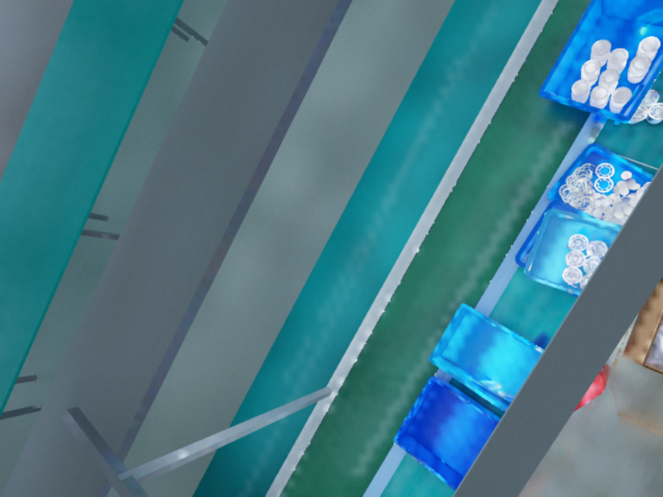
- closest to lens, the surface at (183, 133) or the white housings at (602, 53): the surface at (183, 133)
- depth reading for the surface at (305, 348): 2.02 m
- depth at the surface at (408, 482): 1.74 m
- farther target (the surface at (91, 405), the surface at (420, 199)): the surface at (420, 199)
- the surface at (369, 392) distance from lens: 1.86 m
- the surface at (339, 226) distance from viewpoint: 2.01 m
